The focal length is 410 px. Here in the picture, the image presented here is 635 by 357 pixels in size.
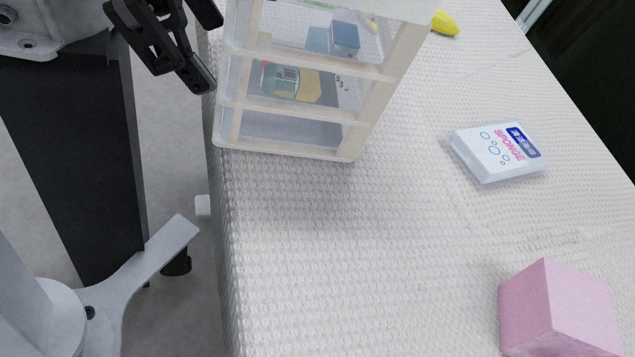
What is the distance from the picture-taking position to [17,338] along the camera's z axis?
0.50 meters

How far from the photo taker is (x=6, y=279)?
0.45 metres

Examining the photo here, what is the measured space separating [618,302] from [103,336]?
0.81 metres

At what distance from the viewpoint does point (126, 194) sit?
68.7 centimetres

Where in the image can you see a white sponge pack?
(497, 163)

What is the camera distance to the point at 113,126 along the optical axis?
0.55 meters

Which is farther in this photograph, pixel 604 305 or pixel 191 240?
pixel 191 240

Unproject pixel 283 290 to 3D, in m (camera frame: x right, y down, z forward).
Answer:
(-0.030, 0.101, 0.363)

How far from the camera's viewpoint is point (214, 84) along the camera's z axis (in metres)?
0.35

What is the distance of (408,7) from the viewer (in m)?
0.31

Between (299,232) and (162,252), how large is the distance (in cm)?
58.4

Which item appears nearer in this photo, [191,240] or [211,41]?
[211,41]

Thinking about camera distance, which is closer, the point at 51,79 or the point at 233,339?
the point at 233,339

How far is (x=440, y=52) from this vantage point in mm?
666

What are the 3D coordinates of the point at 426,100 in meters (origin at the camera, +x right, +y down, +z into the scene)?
(0.156, -0.111, 0.581)

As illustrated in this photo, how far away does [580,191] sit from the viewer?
0.56m

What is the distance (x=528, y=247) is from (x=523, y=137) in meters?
0.16

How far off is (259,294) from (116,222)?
513 millimetres
